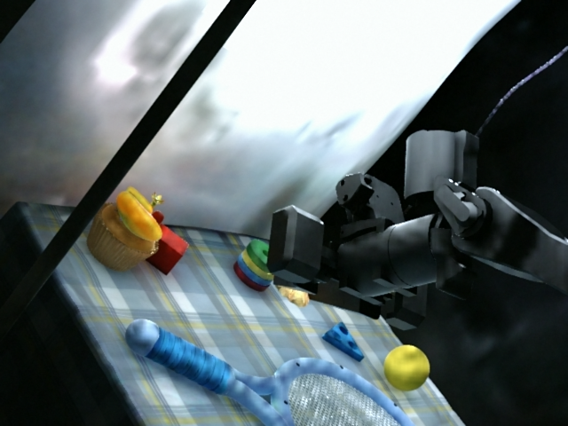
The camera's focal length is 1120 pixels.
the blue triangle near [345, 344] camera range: 120 centimeters.
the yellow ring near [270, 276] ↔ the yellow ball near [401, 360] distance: 17 centimeters.
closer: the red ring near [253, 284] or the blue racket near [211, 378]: The blue racket.
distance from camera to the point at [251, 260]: 117 centimeters.
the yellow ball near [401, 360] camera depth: 120 centimeters.
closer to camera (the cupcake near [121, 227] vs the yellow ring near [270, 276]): The cupcake.
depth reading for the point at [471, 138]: 98 centimeters.
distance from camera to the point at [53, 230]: 101 centimeters.
